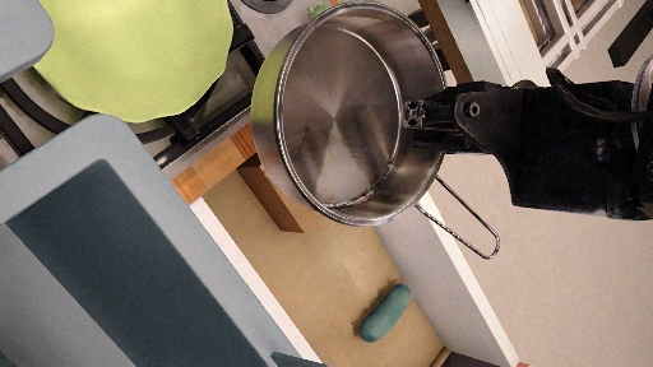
the depth at the point at [468, 0]? Answer: 16.1 in, roughly.
The teal capsule at pixel [397, 295] — depth? Answer: Somewhere near 18.8 in.
depth from camera for the point at [290, 283] Answer: About 17.0 in.
